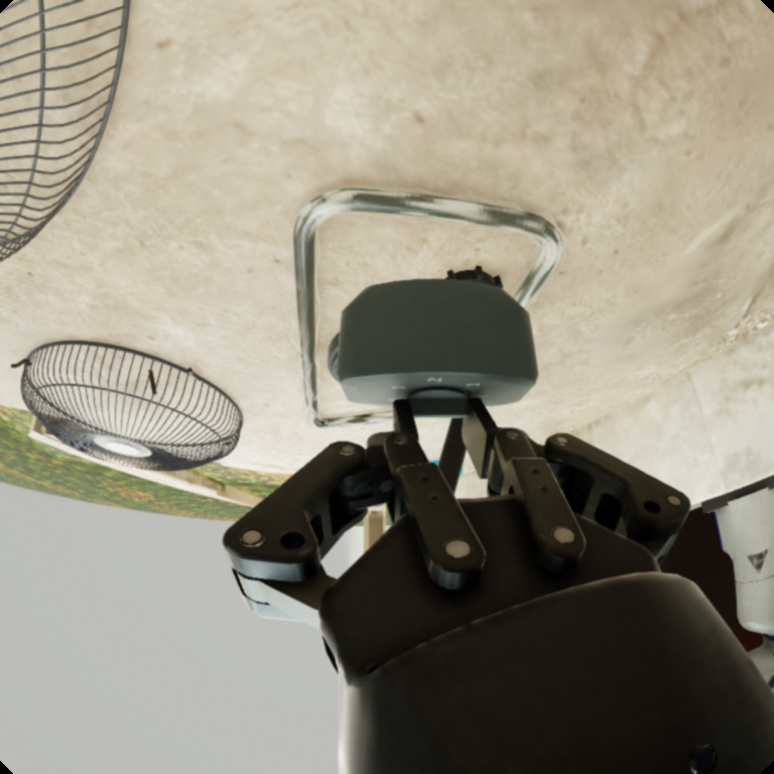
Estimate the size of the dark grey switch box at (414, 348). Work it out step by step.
Actual size ≈ 8.6 cm
Edges: (338, 348), (535, 348)
Apparent size = 535 - 338 = 197 px
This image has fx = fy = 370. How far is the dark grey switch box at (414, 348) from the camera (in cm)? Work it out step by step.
Depth = focal length · actual size / apparent size = 370 · 8.6 / 197 = 16.2 cm
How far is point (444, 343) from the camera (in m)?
0.148
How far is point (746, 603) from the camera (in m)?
0.305
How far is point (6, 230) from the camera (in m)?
0.111
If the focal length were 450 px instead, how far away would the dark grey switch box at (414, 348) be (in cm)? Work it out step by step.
Depth = focal length · actual size / apparent size = 450 · 8.6 / 197 = 19.6 cm
